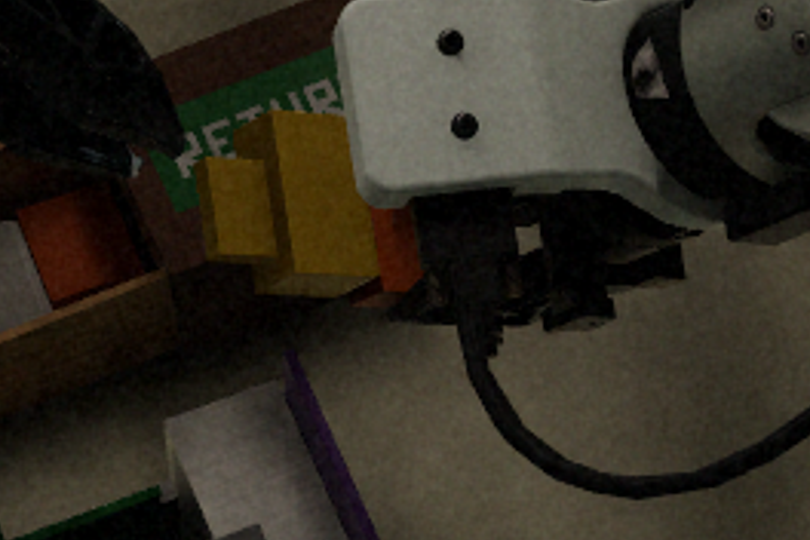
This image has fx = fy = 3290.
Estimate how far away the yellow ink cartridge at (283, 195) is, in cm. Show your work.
Actual size ≈ 4.7 cm
Edges: (271, 110), (297, 293)
Size in pixels = √((297 - 271)² + (293 - 110)²) = 185 px
Depth = focal length · actual size / size in pixels = 3290 · 4.7 / 185 = 83.6 cm
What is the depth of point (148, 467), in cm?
94.4
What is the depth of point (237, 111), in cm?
93.6
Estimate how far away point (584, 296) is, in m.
0.785
